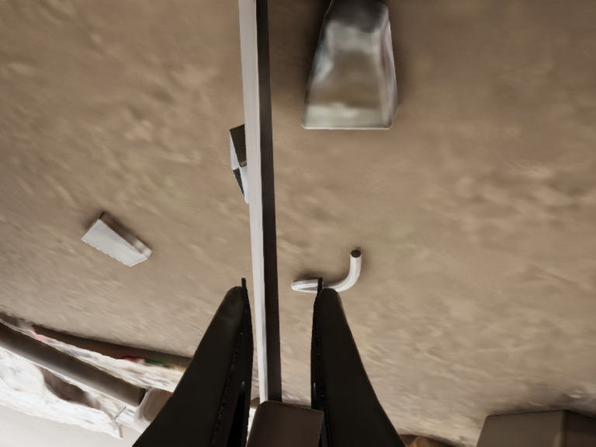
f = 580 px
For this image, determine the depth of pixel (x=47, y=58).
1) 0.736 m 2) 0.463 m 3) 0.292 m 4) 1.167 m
3
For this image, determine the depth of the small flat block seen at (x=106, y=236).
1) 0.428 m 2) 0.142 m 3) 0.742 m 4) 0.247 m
1
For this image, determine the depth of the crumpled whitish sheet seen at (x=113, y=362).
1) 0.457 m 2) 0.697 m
2
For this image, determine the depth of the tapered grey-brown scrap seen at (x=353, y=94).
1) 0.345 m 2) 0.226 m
2
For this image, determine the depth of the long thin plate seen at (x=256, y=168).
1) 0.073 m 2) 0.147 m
2
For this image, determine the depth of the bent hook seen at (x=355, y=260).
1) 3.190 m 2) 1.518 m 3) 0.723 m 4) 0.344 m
4
